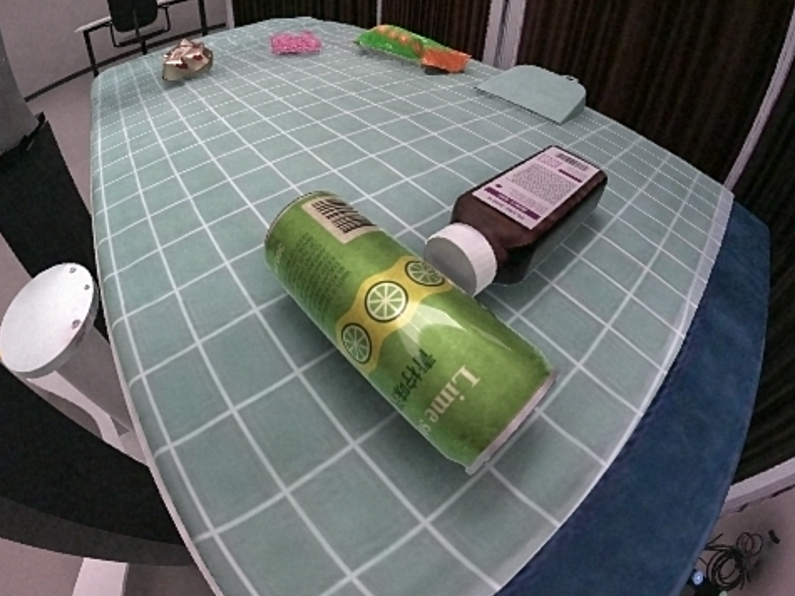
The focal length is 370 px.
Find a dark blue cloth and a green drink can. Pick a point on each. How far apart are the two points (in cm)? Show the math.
Dark blue cloth: at (620, 561), depth ≈ 10.3 cm
Green drink can: at (437, 345), depth ≈ 12.5 cm
Difference in the image plane ≈ 13.7 cm
Depth difference = 12.5 - 10.3 = 2.2 cm
Distance = sqrt(difference in the image plane^2 + depth difference^2) = sqrt(13.7^2 + 2.2^2) = 13.9 cm
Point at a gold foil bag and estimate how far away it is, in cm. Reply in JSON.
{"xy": [194, 61], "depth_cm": 49.3}
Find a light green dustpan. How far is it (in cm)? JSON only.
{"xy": [529, 91], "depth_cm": 44.1}
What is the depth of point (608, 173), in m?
0.327
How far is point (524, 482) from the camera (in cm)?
13.6
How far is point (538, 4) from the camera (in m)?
0.553
